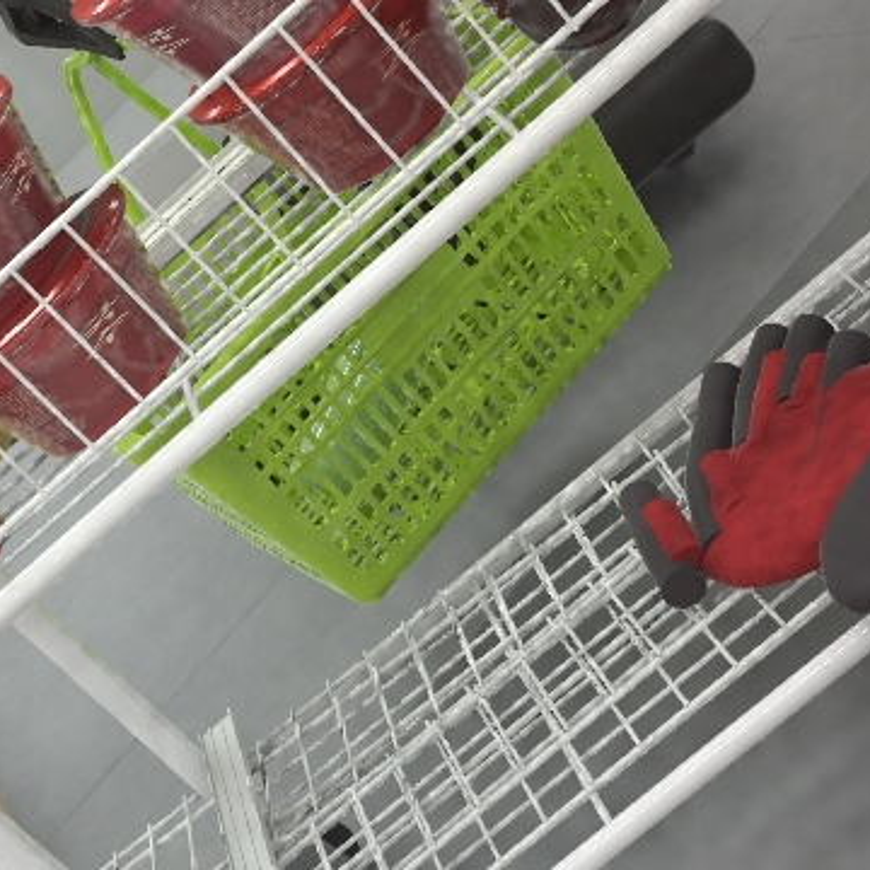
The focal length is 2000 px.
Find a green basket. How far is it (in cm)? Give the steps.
Location: (426, 296)
Endpoints: (263, 550), (647, 214)
Apparent span = √((647 - 263)² + (550 - 214)²) = 510 px
Actual span ≈ 30.1 cm
Distance = focal length × actual span / apparent span = 2000 × 30.1 / 510 = 118.0 cm
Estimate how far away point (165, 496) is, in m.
1.795
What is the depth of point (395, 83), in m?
0.797
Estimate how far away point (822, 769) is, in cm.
96.2
